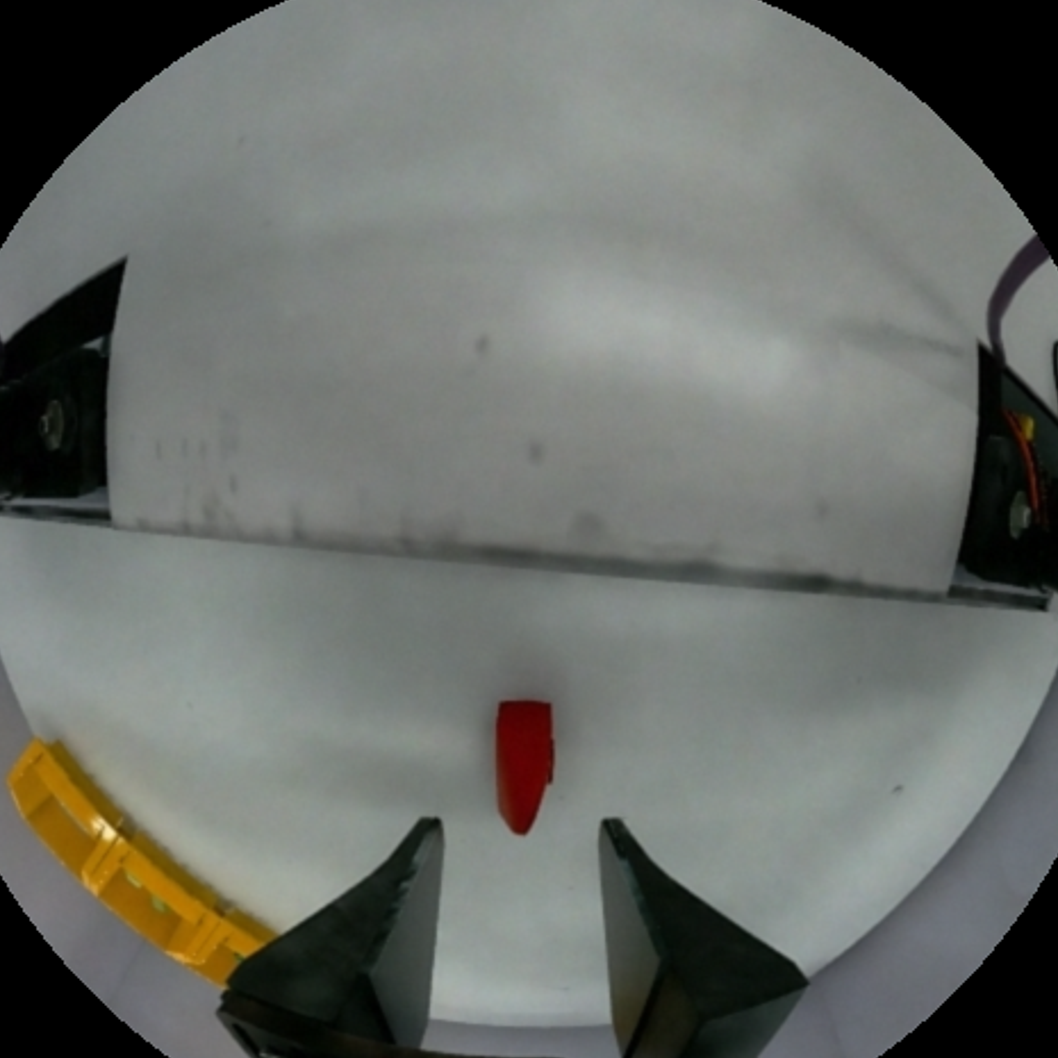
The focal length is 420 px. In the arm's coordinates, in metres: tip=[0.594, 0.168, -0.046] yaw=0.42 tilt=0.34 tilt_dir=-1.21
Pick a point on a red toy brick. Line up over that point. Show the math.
Red toy brick: pixel (515, 738)
Going straight down, the gripper lands at: (522, 827)
Gap right in the picture ≈ -0.002 m
Gap up in the picture ≈ 0.024 m
Picture right, in the arm's axes = (cos(yaw), sin(yaw)) = (cos(0.42), sin(0.42)) = (0.913, 0.408)
Picture up, in the arm's axes = (-sin(yaw), cos(yaw)) = (-0.408, 0.913)
Move = gap right × picture right + gap up × picture up = -0.002 × (0.913, 0.408) + 0.024 × (-0.408, 0.913) = (-0.012, 0.021) m
Target = tip + move = (0.594, 0.168) + (-0.012, 0.021) = (0.582, 0.189) m
Distance to move = √((-0.012)² + 0.021²) = 0.024 m
Lined up before moving (within 0.02 m)? 0.024 ≥ 0.02, so no
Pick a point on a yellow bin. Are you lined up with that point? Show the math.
Yellow bin: pixel (201, 911)
Going straight down, the gripper lands at: (522, 827)
Gap right in the picture ≈ -0.296 m
Gap up in the picture ≈ -0.247 m
Picture right, in the arm's axes = (cos(yaw), sin(yaw)) = (cos(0.42), sin(0.42)) = (0.913, 0.408)
Picture up, in the arm's axes = (-sin(yaw), cos(yaw)) = (-0.408, 0.913)
Move = gap right × picture right + gap up × picture up = -0.296 × (0.913, 0.408) + (-0.247) × (-0.408, 0.913) = (-0.169, -0.346) m
Target = tip + move = (0.594, 0.168) + (-0.169, -0.346) = (0.425, -0.178) m
Distance to move = √((-0.169)² + (-0.346)²) = 0.385 m
Lined up (within 0.02 m)? 0.385 ≥ 0.02, so no
